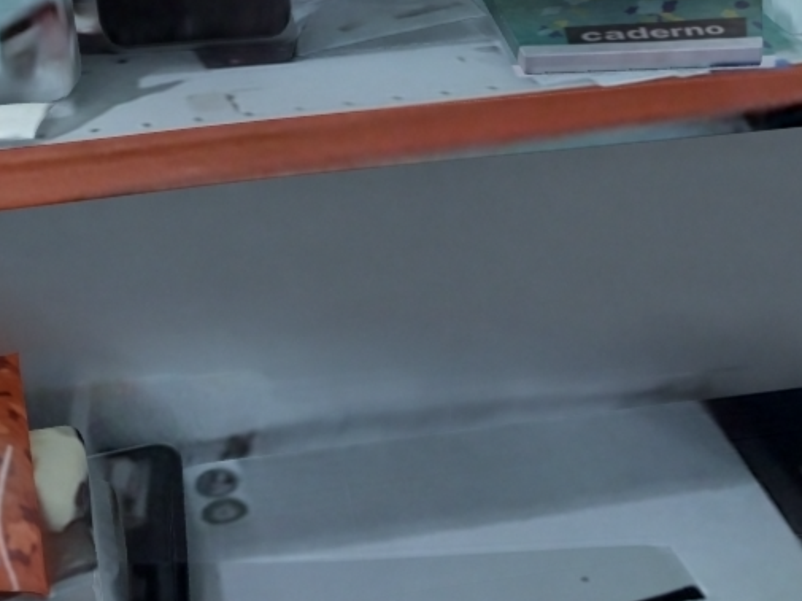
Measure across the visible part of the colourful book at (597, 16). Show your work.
Actual span ≈ 20.9 cm
Edges: (495, 22), (762, 8)
Span in pixels = sqrt((762 - 495)^2 + (22 - 8)^2) = 267 px
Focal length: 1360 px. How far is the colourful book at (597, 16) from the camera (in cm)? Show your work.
Depth = focal length * actual span / span in pixels = 1360 * 20.9 / 267 = 106.5 cm
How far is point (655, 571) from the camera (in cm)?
124.3
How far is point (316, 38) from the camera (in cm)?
105.8
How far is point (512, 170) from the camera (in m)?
1.345
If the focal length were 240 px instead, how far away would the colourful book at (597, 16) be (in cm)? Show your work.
Depth = focal length * actual span / span in pixels = 240 * 20.9 / 267 = 18.8 cm
